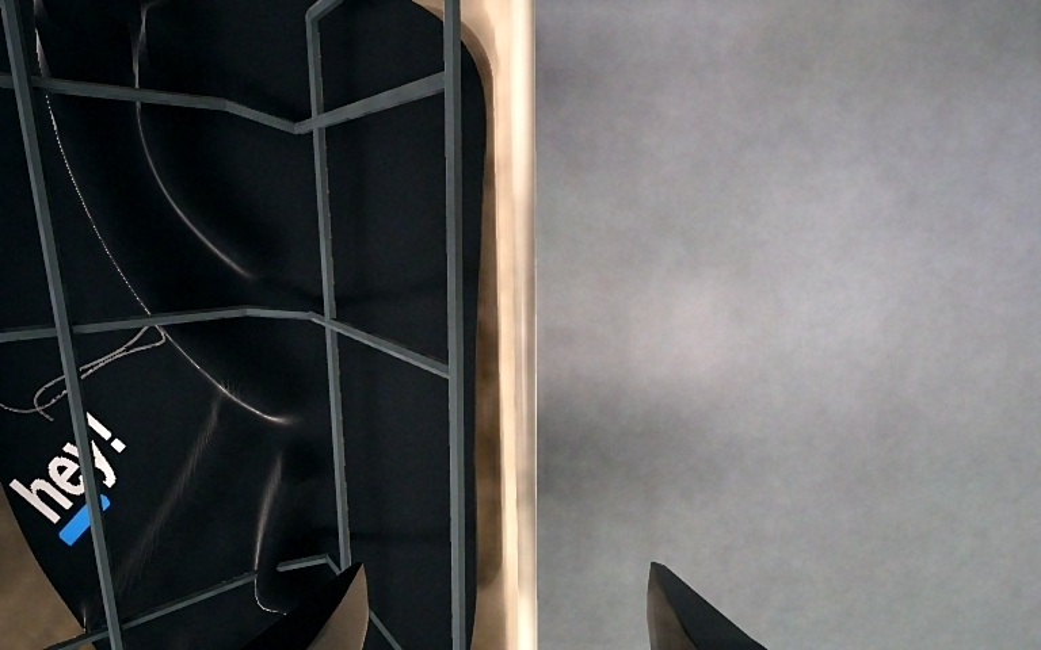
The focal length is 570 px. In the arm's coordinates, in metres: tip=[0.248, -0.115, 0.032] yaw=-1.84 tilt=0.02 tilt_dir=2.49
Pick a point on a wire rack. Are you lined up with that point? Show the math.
Wire rack: pixel (452, 30)
Going straight down, the gripper lands at: (512, 480)
Offset right in the picture ≈ -0.013 m
Offset up in the picture ≈ 0.087 m
Picture right, in the arm's axes = (cos(yaw), sin(yaw)) = (cos(-1.84), sin(-1.84)) = (-0.266, -0.964)
Picture up, in the arm's axes = (-sin(yaw), cos(yaw)) = (0.964, -0.266)
Move = offset right × picture right + offset up × picture up = -0.013 × (-0.266, -0.964) + 0.087 × (0.964, -0.266) = (0.087, -0.011) m
Target = tip + move = (0.248, -0.115) + (0.087, -0.011) = (0.335, -0.126) m
Length of the move = √(0.087² + (-0.011)²) = 0.088 m
Lined up (within 0.02 m)? 0.088 ≥ 0.02, so no
